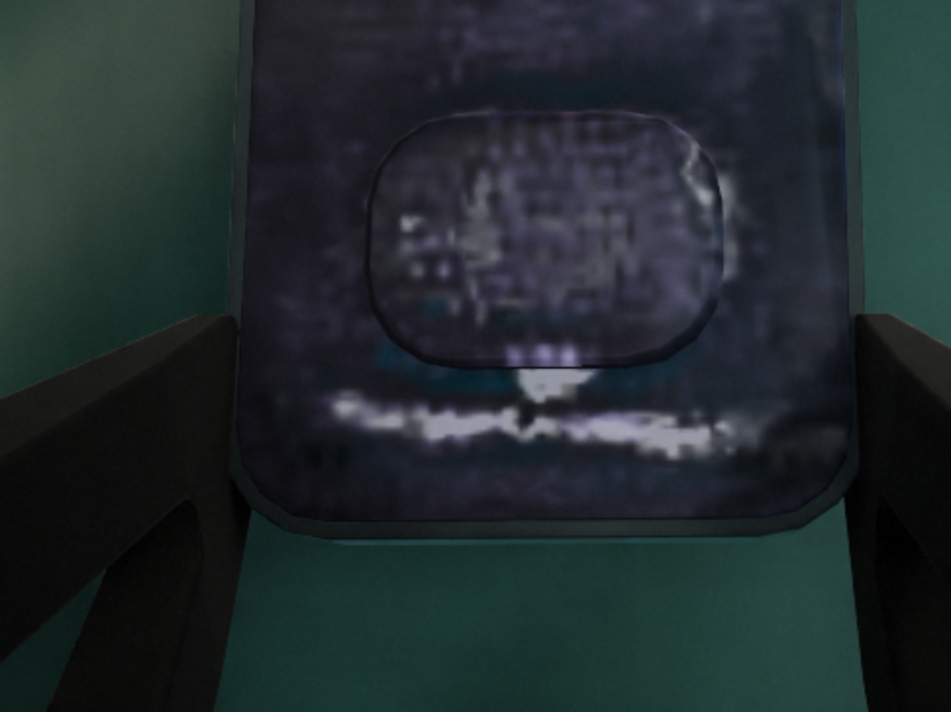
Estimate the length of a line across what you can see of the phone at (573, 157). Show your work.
Real size: about 4.7 cm
Edges: (233, 157), (860, 157)
Size in the image = 860 - 233 = 627 px
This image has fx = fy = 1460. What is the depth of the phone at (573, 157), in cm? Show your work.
Depth = focal length * real size / size in the image = 1460 * 4.7 / 627 = 10.9 cm
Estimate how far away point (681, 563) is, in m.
0.154
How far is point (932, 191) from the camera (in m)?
0.165
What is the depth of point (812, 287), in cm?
10.6
